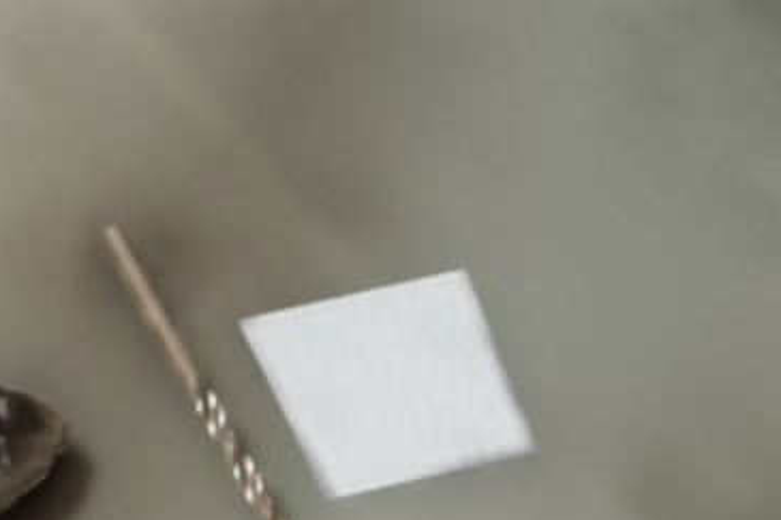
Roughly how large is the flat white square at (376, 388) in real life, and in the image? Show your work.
Physical size ≈ 3.1 cm
Endpoints: (282, 410), (502, 359)
Size in the image = √((502 − 282)² + (410 − 359)²) = 226 px
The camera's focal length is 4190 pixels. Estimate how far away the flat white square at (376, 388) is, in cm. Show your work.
Distance from the camera = focal length × physical size / size in the image = 4190 × 3.1 / 226 = 57.5 cm
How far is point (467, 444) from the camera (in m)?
0.557
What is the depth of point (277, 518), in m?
0.552
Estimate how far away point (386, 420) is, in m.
0.558
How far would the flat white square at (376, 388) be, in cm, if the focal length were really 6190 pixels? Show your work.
Distance from the camera = focal length × physical size / size in the image = 6190 × 3.1 / 226 = 84.9 cm
